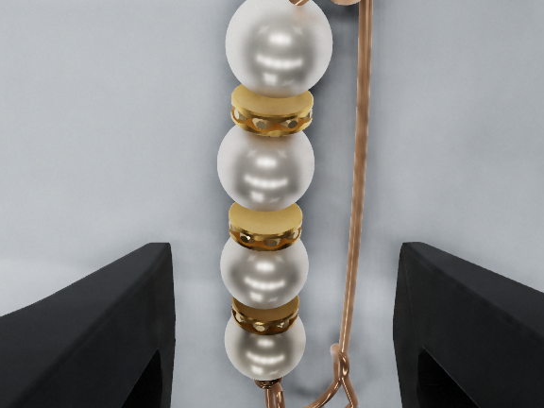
### Estimate depth: the pearl brooch at (x=278, y=163).
~0.083 meters.

### How much distance separates the camera from the spot at (x=451, y=8)?
~0.084 meters.

### Could you estimate how far the spot at (x=198, y=193) is from the camera?
~0.098 meters.

### Length of the straight line joining the spot at (x=208, y=153) and the pearl brooch at (x=278, y=163)?
~0.015 meters.

### In this picture, how far from the camera is the spot at (x=342, y=190)?
~0.098 meters.

### Can you estimate how far the spot at (x=342, y=190) is from the spot at (x=82, y=114)?
~0.034 meters.

